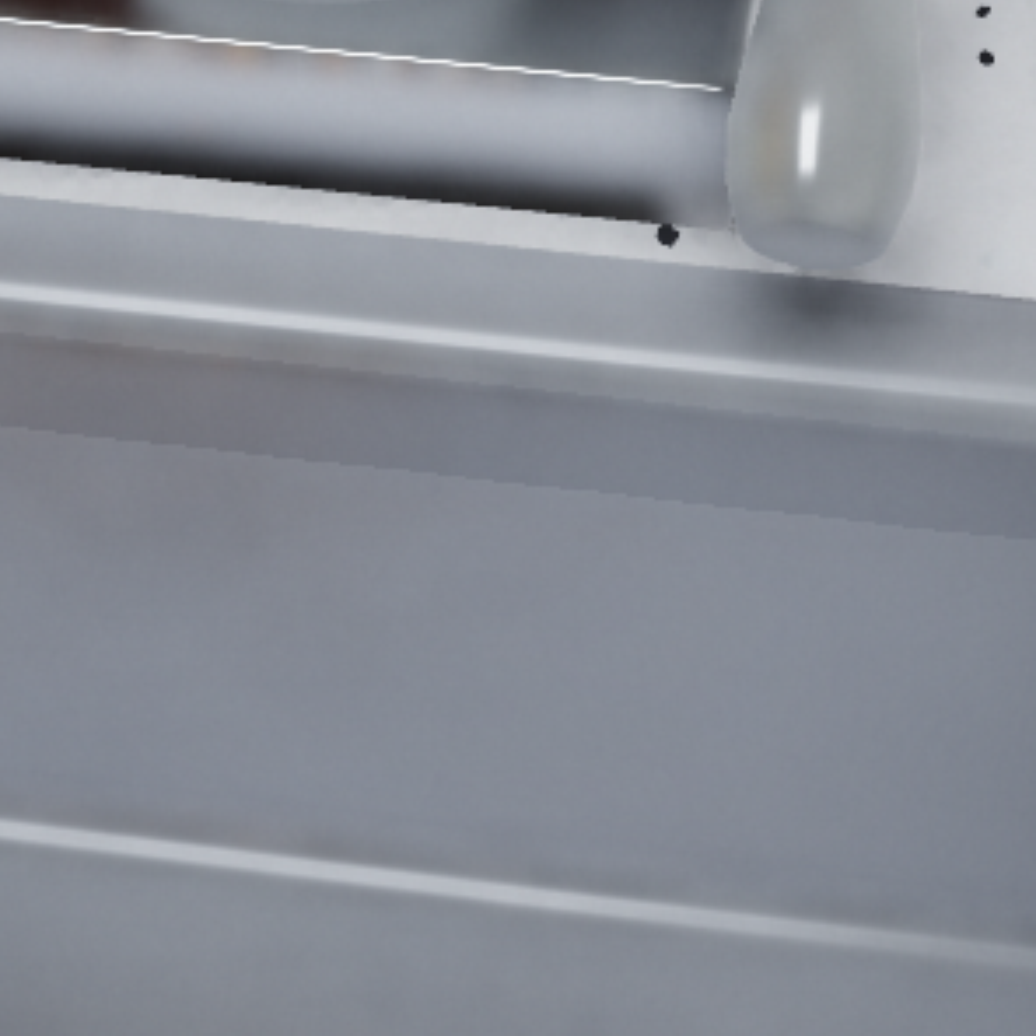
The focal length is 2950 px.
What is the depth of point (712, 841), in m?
0.289
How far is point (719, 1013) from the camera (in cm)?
28.4
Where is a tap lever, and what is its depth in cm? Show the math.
Position in the image: (859, 166)
Endpoints: (752, 33), (919, 43)
Size in the image = √((919 − 752)² + (43 − 33)²) = 167 px
Real size ≈ 1.4 cm
Distance from the camera = focal length × real size ÷ size in the image = 2950 × 1.4 ÷ 167 = 24.7 cm
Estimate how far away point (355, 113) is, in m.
0.269
